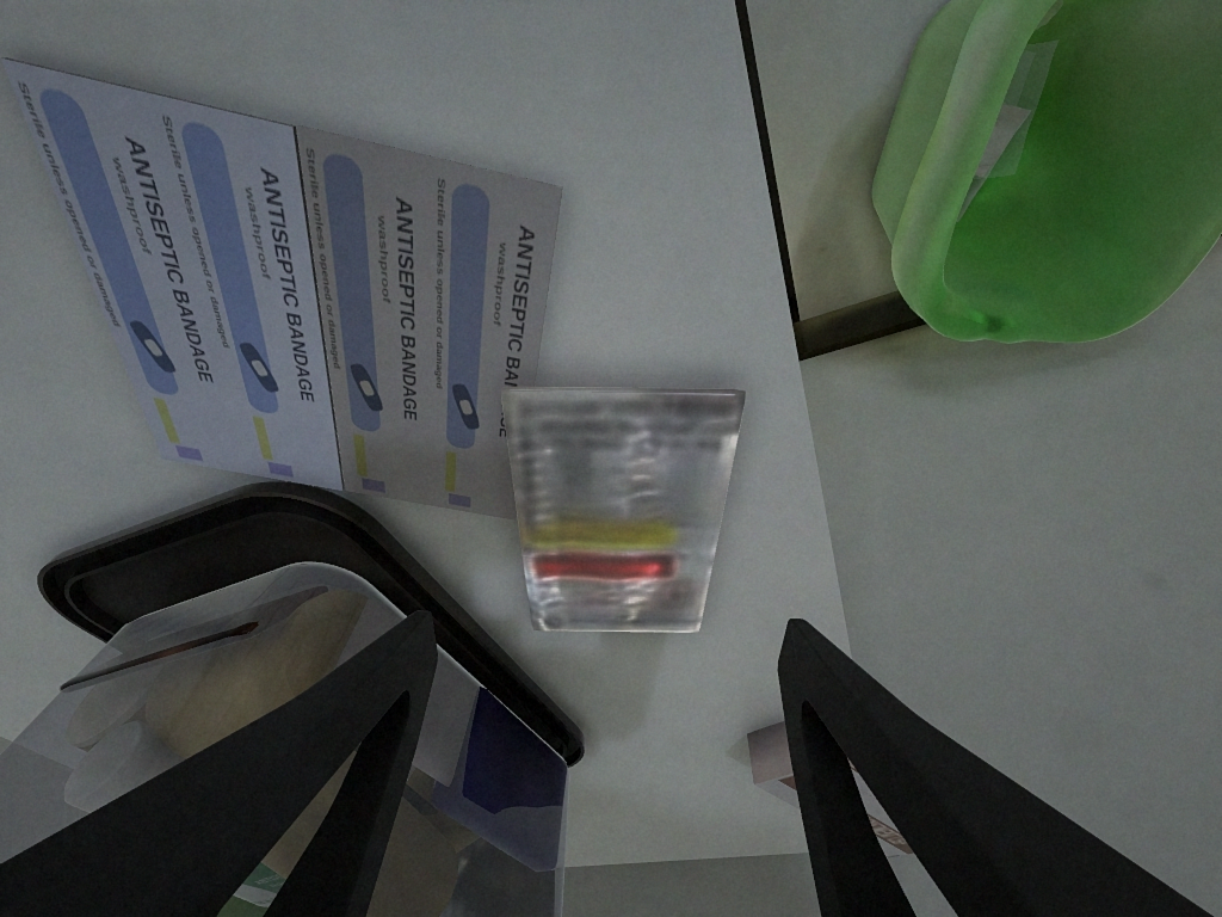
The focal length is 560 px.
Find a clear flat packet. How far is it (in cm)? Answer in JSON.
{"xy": [624, 479], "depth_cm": 14.1}
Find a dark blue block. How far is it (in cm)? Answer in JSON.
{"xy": [494, 742], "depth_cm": 20.1}
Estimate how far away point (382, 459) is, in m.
0.145
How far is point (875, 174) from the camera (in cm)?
67.5
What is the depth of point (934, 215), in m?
0.476
